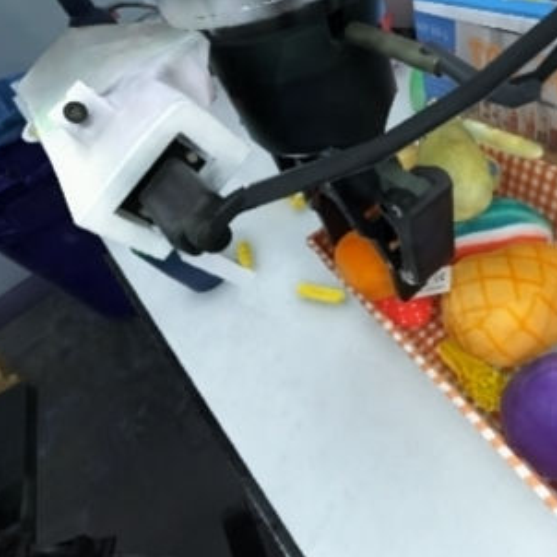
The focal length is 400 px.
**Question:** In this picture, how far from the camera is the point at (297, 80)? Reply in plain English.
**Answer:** The point at (297, 80) sits about 5.9 in away.

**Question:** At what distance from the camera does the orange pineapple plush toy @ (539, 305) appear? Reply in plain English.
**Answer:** Around 8.2 in.

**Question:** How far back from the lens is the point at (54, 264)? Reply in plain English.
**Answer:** The depth is 66.3 in.

